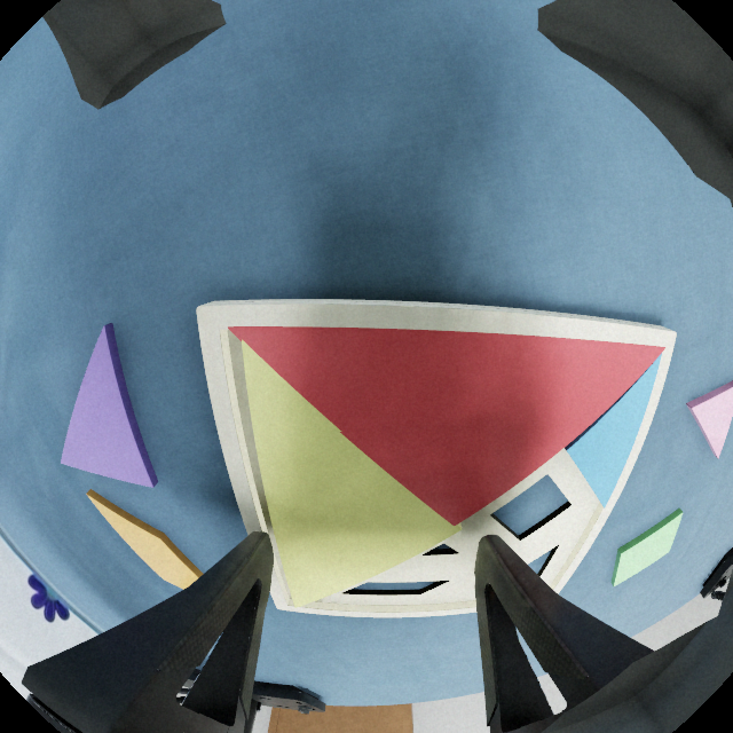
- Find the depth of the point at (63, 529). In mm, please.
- 126 millimetres, roughly.
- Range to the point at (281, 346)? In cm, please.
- 7.2 centimetres or so.
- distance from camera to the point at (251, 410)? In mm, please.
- Approximately 78 millimetres.
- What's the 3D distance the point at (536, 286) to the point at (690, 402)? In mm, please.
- Just about 89 millimetres.
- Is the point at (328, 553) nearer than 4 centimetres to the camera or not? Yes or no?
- No
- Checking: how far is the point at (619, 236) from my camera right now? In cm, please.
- 6.6 centimetres, roughly.
